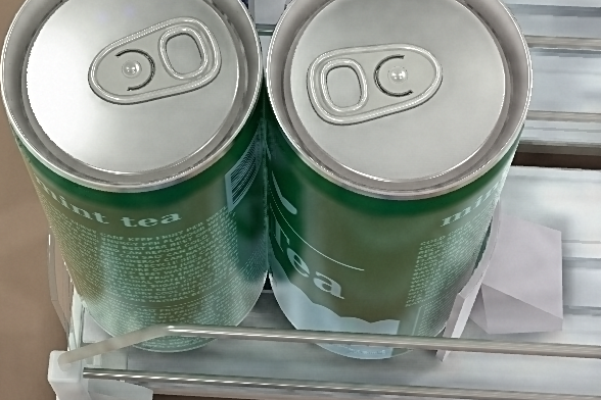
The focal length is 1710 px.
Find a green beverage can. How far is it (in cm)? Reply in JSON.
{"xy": [131, 208], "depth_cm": 33.6}
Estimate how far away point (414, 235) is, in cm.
34.5
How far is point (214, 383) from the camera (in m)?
0.418
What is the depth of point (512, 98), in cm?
33.7
